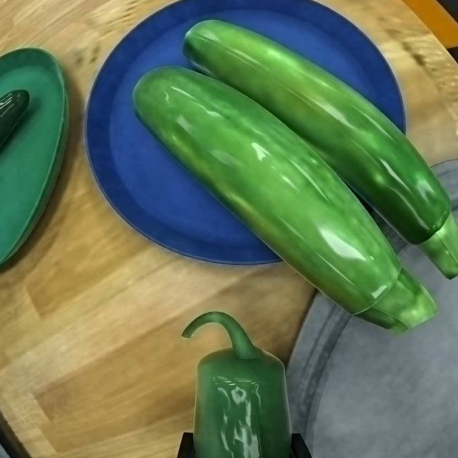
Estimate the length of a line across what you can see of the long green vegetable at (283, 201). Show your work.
True size ≈ 3.9 cm
Edge pixels: (254, 234), (322, 159)
Apparent size = √((322 − 254)² + (234 − 159)²) = 101 px
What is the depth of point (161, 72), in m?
0.12
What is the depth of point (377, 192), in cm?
10.7
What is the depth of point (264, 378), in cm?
8.7
